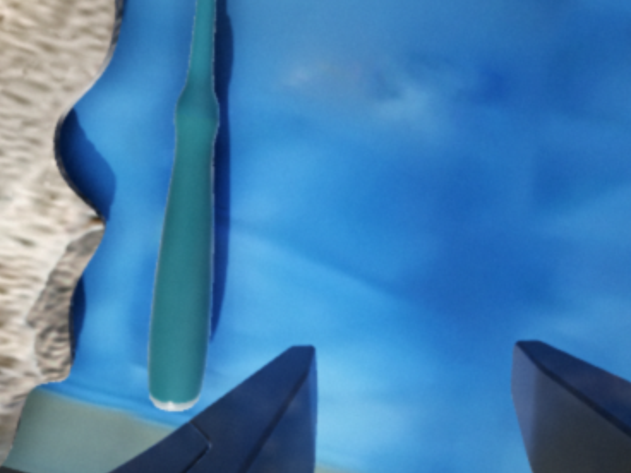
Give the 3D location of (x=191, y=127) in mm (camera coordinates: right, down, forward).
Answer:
(-30, -27, 160)

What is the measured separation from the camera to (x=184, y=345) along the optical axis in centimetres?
17.1

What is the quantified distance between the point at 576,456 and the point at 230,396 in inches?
1.79

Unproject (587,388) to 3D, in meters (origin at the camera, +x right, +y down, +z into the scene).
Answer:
(0.035, 0.020, 0.080)

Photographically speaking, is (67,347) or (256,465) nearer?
(256,465)

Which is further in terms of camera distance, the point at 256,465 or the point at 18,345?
the point at 18,345

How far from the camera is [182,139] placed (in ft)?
0.530

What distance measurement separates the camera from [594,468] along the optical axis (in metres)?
0.075

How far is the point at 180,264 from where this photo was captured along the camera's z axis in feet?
0.546

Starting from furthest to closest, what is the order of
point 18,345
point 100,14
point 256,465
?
point 18,345 → point 100,14 → point 256,465

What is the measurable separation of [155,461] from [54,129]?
0.401 feet

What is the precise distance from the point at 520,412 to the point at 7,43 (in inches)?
5.49

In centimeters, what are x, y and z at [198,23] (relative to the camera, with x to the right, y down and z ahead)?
(-2.8, -5.1, 15.7)

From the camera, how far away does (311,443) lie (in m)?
0.095

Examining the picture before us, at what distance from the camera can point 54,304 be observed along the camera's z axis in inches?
6.96

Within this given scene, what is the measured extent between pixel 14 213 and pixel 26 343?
0.036 meters

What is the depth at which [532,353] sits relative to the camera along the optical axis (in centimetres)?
9.6

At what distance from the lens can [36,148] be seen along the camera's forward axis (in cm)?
16.6

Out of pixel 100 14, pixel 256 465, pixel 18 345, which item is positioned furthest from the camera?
pixel 18 345

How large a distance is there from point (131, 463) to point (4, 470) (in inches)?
13.28

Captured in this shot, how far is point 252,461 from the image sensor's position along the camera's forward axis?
0.065m
